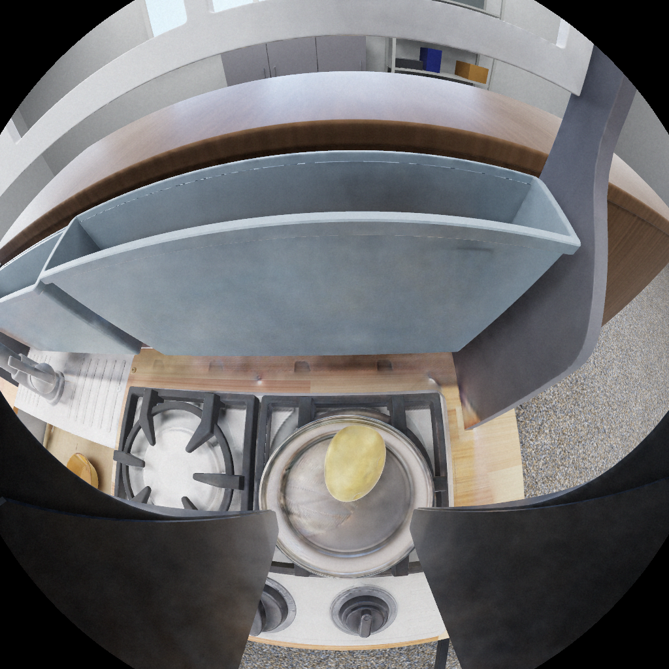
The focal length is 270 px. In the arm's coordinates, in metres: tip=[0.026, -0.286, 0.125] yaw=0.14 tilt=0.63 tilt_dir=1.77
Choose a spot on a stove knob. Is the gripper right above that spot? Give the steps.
Stove knob: pixel (353, 618)
Where the gripper would land: (345, 498)
Error right in the picture: about 0.006 m
Error up in the picture: about -0.097 m
Picture right, in the arm's axes = (cos(yaw), sin(yaw)) = (cos(0.14), sin(0.14)) = (0.990, 0.140)
Picture up, in the arm's axes = (-sin(yaw), cos(yaw)) = (-0.140, 0.990)
Move = error right * picture right + error up * picture up = 0.006 * (0.990, 0.140) + (-0.097) * (-0.140, 0.990) = (0.020, -0.095) m
Goal = tip + move = (0.026, -0.286) + (0.020, -0.095) = (0.046, -0.381) m
Distance to move = sqrt(0.020^2 + (-0.095)^2) = 0.097 m
Lined up (within 0.02 m)? 0.097 >= 0.02, so no
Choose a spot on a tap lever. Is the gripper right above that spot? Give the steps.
Tap lever: pixel (38, 375)
Where the gripper would land: (345, 498)
Error right in the picture: about -0.334 m
Error up in the picture: about 0.059 m
Picture right, in the arm's axes = (cos(yaw), sin(yaw)) = (cos(0.14), sin(0.14)) = (0.990, 0.140)
Picture up, in the arm's axes = (-sin(yaw), cos(yaw)) = (-0.140, 0.990)
Move = error right * picture right + error up * picture up = -0.334 * (0.990, 0.140) + 0.059 * (-0.140, 0.990) = (-0.339, 0.012) m
Goal = tip + move = (0.026, -0.286) + (-0.339, 0.012) = (-0.313, -0.274) m
Distance to move = sqrt((-0.339)^2 + 0.012^2) = 0.339 m
Lined up (within 0.02 m)? 0.339 >= 0.02, so no
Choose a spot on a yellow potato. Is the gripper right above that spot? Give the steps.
Yellow potato: pixel (355, 448)
Where the gripper would land: (345, 498)
Error right in the picture: about 0.005 m
Error up in the picture: about 0.031 m
Picture right, in the arm's axes = (cos(yaw), sin(yaw)) = (cos(0.14), sin(0.14)) = (0.990, 0.140)
Picture up, in the arm's axes = (-sin(yaw), cos(yaw)) = (-0.140, 0.990)
Move = error right * picture right + error up * picture up = 0.005 * (0.990, 0.140) + 0.031 * (-0.140, 0.990) = (0.001, 0.031) m
Goal = tip + move = (0.026, -0.286) + (0.001, 0.031) = (0.027, -0.255) m
Distance to move = sqrt(0.001^2 + 0.031^2) = 0.031 m
Lined up (within 0.02 m)? 0.031 >= 0.02, so no
